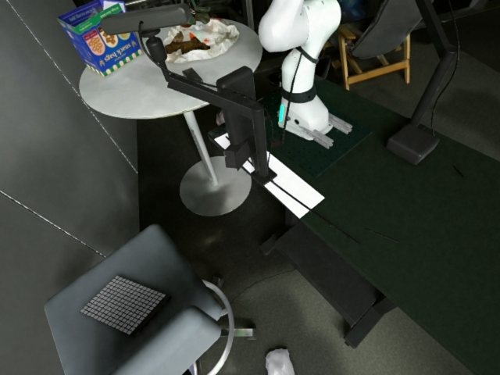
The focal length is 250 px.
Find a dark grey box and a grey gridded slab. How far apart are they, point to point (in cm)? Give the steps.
Dark grey box: pixel (404, 141), depth ≈ 83.4 cm
Grey gridded slab: pixel (119, 312), depth ≈ 78.1 cm
Gap in the image plane ≈ 105.0 cm
Depth gap = 83.4 − 78.1 = 5.3 cm
Straight-line distance = √(gap in the image plane² + depth gap²) = √(105.0² + 5.3²) = 105.1 cm
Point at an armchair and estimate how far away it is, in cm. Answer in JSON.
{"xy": [362, 44], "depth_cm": 224.0}
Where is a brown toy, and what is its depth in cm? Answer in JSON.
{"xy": [192, 46], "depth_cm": 121.9}
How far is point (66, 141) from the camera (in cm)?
136.5
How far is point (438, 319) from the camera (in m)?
0.582
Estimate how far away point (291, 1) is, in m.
0.666
